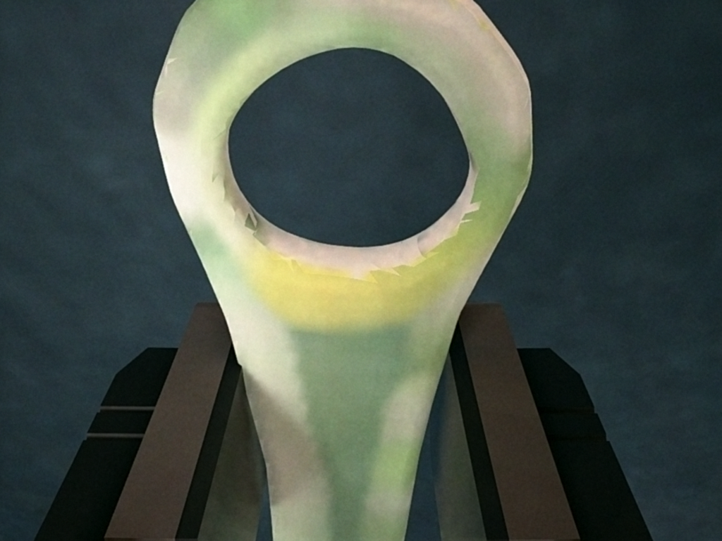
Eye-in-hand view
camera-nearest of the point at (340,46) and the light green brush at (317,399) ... The point at (340,46).
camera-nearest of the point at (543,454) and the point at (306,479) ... The point at (543,454).
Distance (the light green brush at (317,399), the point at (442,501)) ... 1.9 centimetres.
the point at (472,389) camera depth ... 7.4 centimetres.
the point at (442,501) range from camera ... 8.6 centimetres.
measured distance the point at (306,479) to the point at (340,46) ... 4.7 centimetres.
